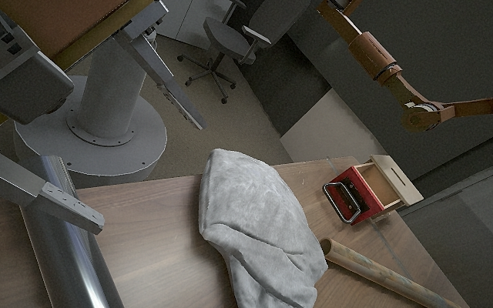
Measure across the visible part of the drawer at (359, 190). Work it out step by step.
Actual size ~ 11.4 cm
Edge pixels: (346, 170), (374, 214)
Apparent size = sqrt((374 - 346)**2 + (214 - 170)**2) = 52 px
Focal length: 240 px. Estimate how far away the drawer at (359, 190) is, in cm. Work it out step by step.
Distance from the camera = focal length * actual size / apparent size = 240 * 11.4 / 52 = 52.6 cm
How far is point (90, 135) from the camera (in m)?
0.904
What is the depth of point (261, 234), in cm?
32.5
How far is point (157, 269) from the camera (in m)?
0.270
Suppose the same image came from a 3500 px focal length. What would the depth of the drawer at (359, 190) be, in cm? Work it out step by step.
Distance from the camera = focal length * actual size / apparent size = 3500 * 11.4 / 52 = 767.3 cm
